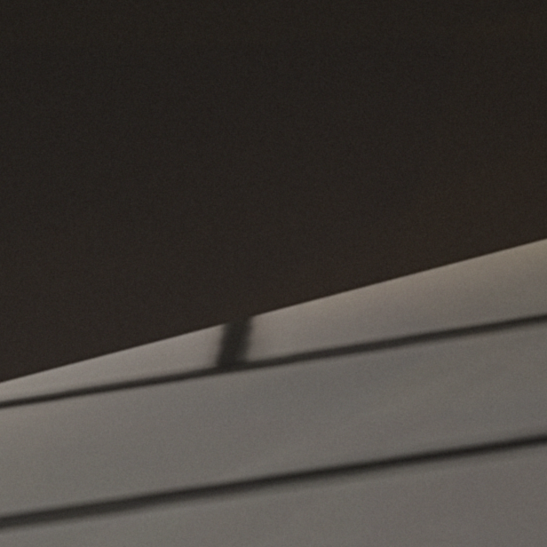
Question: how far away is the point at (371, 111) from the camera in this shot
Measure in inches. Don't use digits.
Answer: twenty inches

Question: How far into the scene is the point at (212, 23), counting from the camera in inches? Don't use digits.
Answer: nineteen inches

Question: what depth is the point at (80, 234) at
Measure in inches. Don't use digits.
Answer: nineteen inches

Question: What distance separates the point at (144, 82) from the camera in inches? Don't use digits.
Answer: nineteen inches

